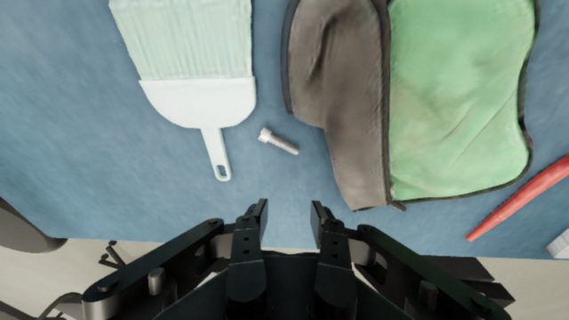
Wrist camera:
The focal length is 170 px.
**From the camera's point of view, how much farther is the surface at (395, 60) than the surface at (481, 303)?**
Approximately 93 mm.

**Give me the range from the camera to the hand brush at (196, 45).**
It's 155 mm away.

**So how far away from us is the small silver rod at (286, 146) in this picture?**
The camera is 199 mm from the small silver rod at (286, 146).

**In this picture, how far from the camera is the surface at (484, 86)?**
148 mm or so.

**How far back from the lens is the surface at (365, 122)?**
Estimated at 159 mm.

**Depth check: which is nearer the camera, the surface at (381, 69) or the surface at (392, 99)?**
The surface at (381, 69) is closer.

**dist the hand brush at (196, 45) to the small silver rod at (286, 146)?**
Around 128 mm.

